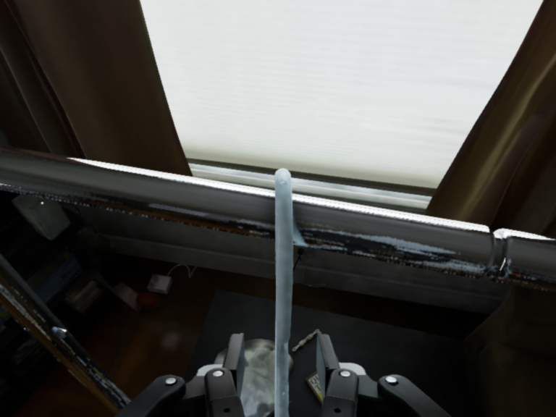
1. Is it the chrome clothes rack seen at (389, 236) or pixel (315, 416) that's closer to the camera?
It's the chrome clothes rack seen at (389, 236).
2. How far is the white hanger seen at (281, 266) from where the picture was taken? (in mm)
146 millimeters from the camera.
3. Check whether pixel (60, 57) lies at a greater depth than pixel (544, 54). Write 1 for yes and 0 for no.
1
